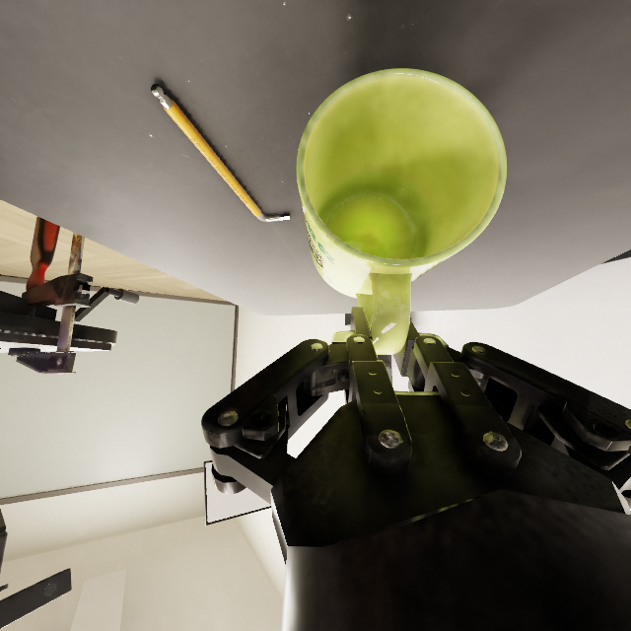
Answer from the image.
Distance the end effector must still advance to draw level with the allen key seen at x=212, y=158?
Depth-wise, along the approach, the allen key seen at x=212, y=158 lies in front of the fingers by 91 mm.

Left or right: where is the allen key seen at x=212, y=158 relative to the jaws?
Aligning the TCP with the allen key seen at x=212, y=158 requires a shift to the left.

